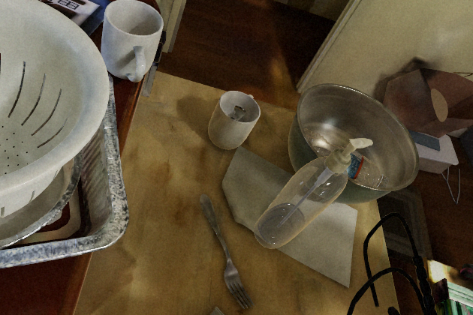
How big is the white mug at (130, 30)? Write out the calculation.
Physical size ≈ 11.8 cm
Edges: (119, 77), (138, 0)
Size in pixels = √((138 - 119)² + (77 - 0)²) = 79 px
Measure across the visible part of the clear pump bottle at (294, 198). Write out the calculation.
Physical size ≈ 6.8 cm
Edges: (283, 187), (314, 218)
Size in pixels = √((314 - 283)² + (218 - 187)²) = 44 px
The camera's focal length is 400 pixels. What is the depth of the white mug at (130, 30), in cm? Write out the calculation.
Depth = focal length × physical size / size in pixels = 400 × 11.8 / 79 = 59.7 cm
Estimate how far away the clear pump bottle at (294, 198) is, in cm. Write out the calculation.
Depth = focal length × physical size / size in pixels = 400 × 6.8 / 44 = 61.8 cm
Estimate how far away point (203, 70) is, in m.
2.366
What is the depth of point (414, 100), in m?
2.161
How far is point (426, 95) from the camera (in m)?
2.080
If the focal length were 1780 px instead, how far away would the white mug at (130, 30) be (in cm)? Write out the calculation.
Depth = focal length × physical size / size in pixels = 1780 × 11.8 / 79 = 265.9 cm
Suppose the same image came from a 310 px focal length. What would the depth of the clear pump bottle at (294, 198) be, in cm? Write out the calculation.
Depth = focal length × physical size / size in pixels = 310 × 6.8 / 44 = 47.9 cm
